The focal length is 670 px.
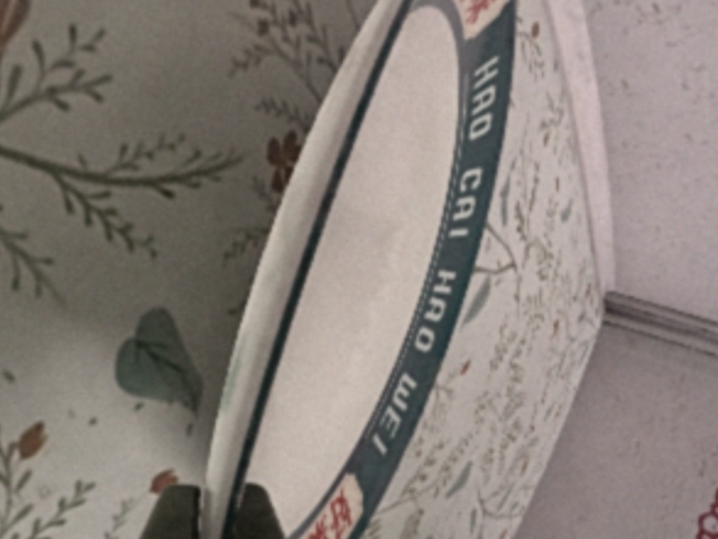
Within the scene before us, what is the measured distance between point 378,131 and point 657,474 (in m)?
0.620

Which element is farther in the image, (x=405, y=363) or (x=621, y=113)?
(x=621, y=113)

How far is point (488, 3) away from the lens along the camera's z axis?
162mm

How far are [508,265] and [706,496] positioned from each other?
17.91 inches

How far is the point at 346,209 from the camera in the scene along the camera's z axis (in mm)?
124

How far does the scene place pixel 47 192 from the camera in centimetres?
10.0

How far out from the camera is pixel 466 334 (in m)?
0.288

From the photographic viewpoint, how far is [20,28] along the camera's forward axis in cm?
8.7

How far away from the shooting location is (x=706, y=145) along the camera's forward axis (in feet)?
1.323

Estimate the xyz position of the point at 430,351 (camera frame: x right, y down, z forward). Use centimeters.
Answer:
(2.5, 2.9, 23.4)

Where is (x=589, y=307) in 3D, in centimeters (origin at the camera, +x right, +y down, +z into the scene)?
(19.7, 3.3, 54.8)

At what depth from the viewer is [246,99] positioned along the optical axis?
0.135 m

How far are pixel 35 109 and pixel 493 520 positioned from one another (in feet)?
1.510

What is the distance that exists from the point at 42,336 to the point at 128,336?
0.020 metres

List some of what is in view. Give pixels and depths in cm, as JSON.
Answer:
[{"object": "white plate", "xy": [356, 297], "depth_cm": 15.0}]

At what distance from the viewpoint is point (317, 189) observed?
0.070 meters
